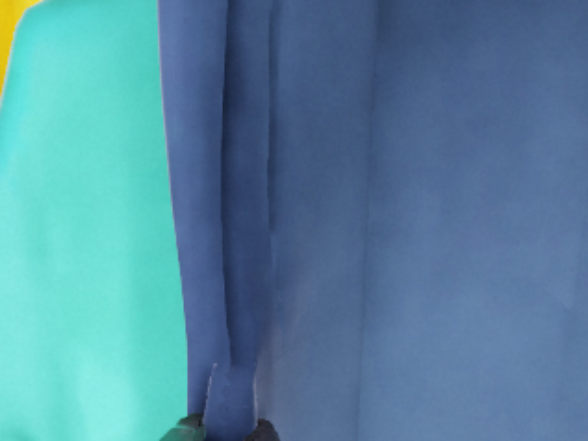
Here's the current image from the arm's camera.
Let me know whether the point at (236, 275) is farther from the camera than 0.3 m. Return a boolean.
false
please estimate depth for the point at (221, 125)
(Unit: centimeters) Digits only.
15.5
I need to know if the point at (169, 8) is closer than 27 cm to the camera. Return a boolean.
true
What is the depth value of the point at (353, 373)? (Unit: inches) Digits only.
7.8
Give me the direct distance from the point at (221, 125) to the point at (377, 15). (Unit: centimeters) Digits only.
6.0
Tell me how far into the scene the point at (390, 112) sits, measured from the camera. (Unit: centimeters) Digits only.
19.5
